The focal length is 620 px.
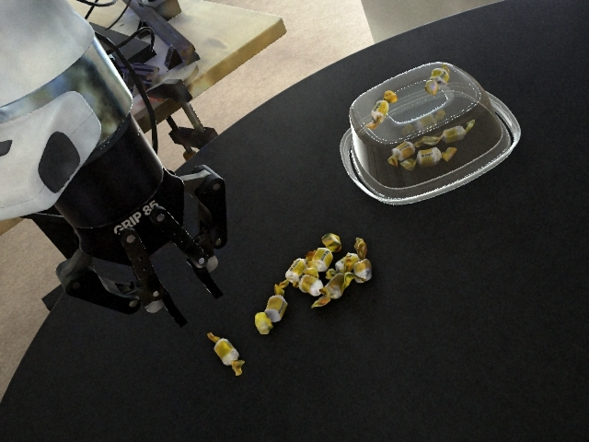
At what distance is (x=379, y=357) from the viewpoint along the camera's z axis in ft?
1.665

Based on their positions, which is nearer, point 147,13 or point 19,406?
point 19,406

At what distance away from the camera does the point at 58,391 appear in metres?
0.615

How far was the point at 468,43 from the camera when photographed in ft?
2.649

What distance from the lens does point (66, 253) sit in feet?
3.357

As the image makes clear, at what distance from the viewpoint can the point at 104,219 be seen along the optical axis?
0.396 meters

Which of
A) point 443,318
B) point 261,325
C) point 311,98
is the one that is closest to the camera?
point 443,318

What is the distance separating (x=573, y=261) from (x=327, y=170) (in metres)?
0.299

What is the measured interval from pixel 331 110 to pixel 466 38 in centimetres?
20.2

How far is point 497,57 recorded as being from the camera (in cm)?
76.0

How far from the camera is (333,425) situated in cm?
47.8

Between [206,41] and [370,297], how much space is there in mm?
656

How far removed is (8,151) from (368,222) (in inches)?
14.86

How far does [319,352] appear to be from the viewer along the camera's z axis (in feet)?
1.750

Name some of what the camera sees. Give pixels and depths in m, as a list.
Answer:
- clear plastic container (414,165): 0.613 m
- yellow wrapped candy (224,345): 0.559 m

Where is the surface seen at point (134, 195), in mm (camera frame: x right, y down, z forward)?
(-102, -16, 395)

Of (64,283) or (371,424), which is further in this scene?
(371,424)

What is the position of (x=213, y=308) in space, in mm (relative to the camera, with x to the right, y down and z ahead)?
(-80, 87, 621)
